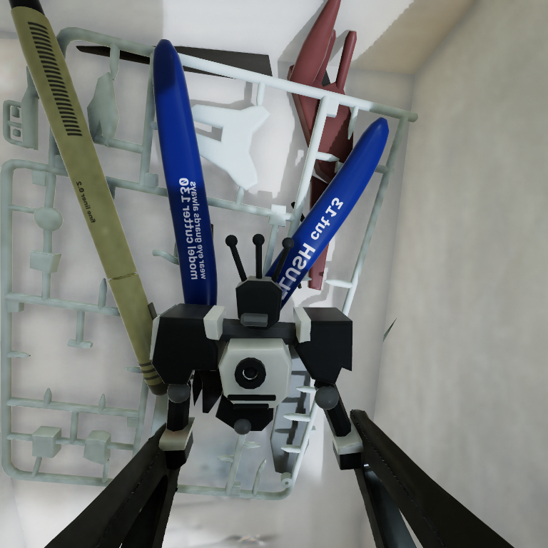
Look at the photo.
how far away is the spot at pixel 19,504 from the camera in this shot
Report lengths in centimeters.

The depth of the spot at pixel 19,504 is 11.4 cm.

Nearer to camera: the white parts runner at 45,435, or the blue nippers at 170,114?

Of the white parts runner at 45,435 and the blue nippers at 170,114, nearest the camera position is the blue nippers.

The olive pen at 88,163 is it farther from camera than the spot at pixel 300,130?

No

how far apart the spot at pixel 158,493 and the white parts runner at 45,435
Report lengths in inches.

The distance from the spot at pixel 158,493 to the white parts runner at 45,435 is 2.8 in.

